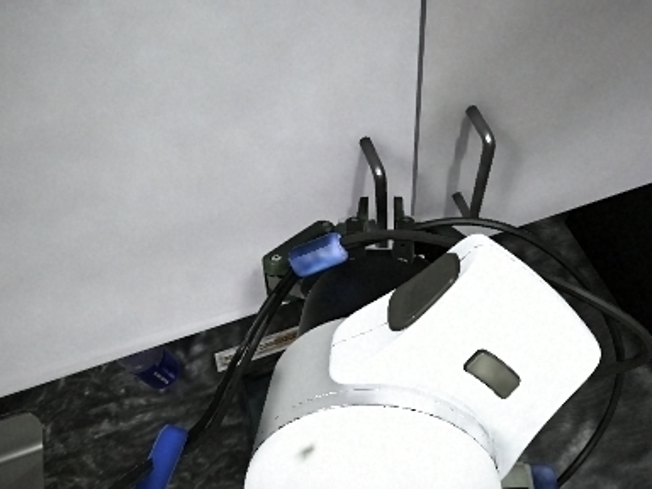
Is the surface at (362, 301) at a shallower depth than the surface at (440, 5)? Write 1 for yes and 0 for no.

1

please estimate depth for the surface at (459, 313)
Give it in inches. Use a full sentence.

Seen from the camera, the surface at (459, 313) lies at a depth of 6.4 inches.

Please tell me the depth of the surface at (520, 31) as seen from the camera. Give it in inches. Use a full sentence.

The surface at (520, 31) sits 11.9 inches from the camera.

Would you say the surface at (204, 29) or the surface at (34, 281) is farther from the camera? Use a full sentence.

Of the pair the surface at (204, 29) and the surface at (34, 281), the one farther out is the surface at (34, 281).

What is the true 3D distance from the surface at (362, 301) to the surface at (34, 281), in inches? Use a full sentence.

The straight-line distance between the surface at (362, 301) and the surface at (34, 281) is 10.0 inches.

depth from camera for the surface at (216, 321)
Give it in inches. Use a full sentence.

From where the picture was taken, the surface at (216, 321) is about 19.2 inches away.

